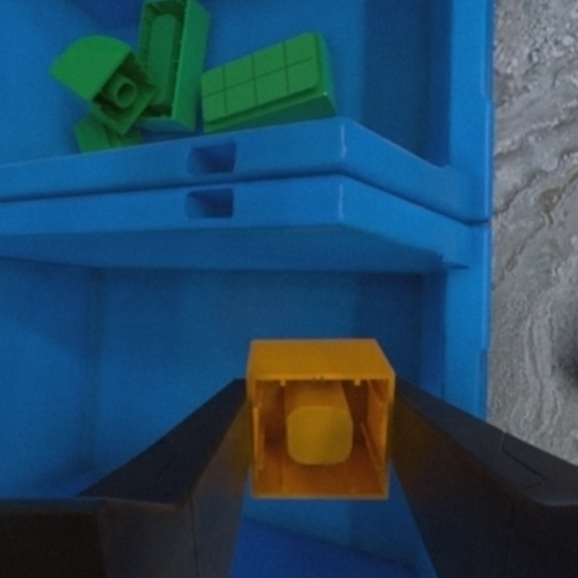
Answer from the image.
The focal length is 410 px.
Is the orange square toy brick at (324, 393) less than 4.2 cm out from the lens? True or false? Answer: false
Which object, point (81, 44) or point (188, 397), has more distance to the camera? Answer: point (188, 397)
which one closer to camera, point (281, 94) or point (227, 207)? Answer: point (227, 207)
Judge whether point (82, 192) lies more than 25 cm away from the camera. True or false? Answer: false
